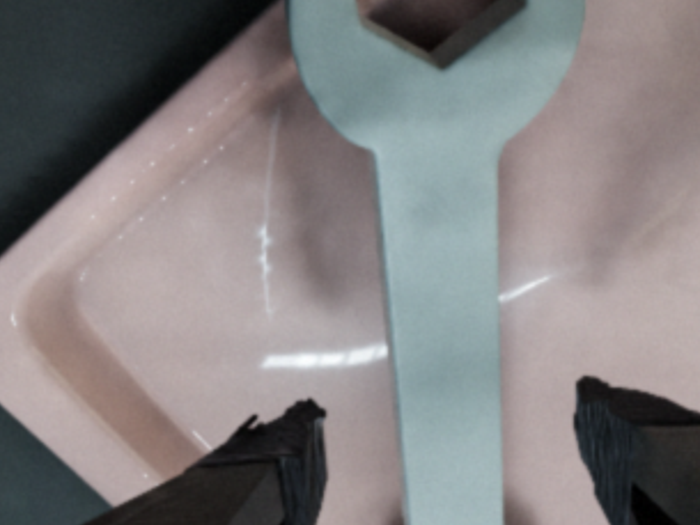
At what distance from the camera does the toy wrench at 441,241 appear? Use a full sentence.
Looking through the camera, the toy wrench at 441,241 is about 13.9 centimeters away.
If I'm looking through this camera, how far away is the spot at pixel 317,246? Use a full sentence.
Seen from the camera, the spot at pixel 317,246 lies at a depth of 16.0 centimeters.
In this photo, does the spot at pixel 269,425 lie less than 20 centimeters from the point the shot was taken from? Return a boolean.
true
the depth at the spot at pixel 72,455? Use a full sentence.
The distance between the lens and the spot at pixel 72,455 is 17.1 centimeters.
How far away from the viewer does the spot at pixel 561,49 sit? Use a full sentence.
Looking through the camera, the spot at pixel 561,49 is about 12.7 centimeters away.
